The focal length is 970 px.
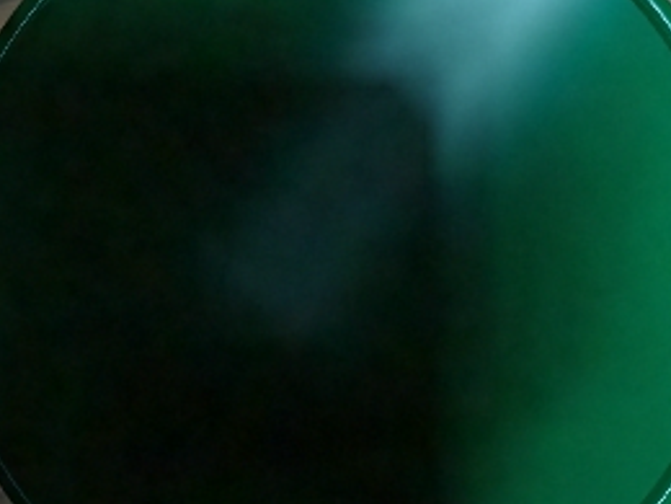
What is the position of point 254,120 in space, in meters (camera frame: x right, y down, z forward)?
(-0.006, -0.010, 0.074)

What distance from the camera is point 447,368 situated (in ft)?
0.254

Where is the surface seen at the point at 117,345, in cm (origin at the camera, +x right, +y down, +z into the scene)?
(-1.7, 0.7, 7.6)

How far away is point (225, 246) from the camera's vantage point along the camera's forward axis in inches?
2.96

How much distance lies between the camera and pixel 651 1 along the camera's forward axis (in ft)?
0.238

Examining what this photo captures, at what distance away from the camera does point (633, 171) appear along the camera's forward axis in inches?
2.96

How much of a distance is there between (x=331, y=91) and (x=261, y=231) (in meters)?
0.012

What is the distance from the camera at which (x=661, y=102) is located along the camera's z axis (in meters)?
0.074

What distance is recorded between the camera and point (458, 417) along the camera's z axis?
7.8 centimetres

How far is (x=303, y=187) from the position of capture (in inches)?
2.94

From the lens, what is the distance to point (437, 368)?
77 mm

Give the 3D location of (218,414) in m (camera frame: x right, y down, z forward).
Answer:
(-0.009, 0.013, 0.077)

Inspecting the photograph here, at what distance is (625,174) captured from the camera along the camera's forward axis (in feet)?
0.247
